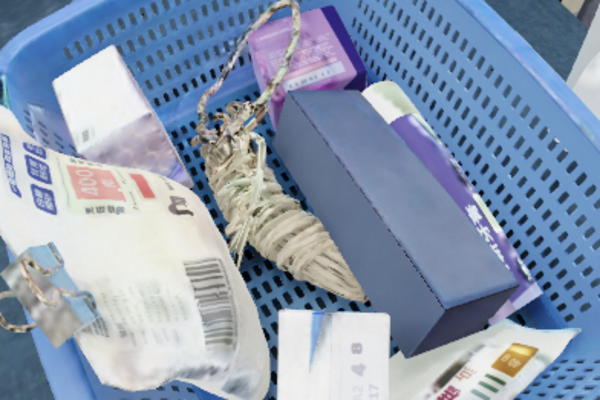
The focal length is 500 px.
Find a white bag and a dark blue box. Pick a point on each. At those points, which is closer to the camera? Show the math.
White bag: pixel (149, 299), depth ≈ 17.6 cm
Dark blue box: pixel (407, 222), depth ≈ 22.2 cm
Compare the depths: 17.6 < 22.2
Closer to the camera: white bag
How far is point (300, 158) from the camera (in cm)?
27.0
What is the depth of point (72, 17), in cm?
23.5
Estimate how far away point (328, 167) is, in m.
0.248
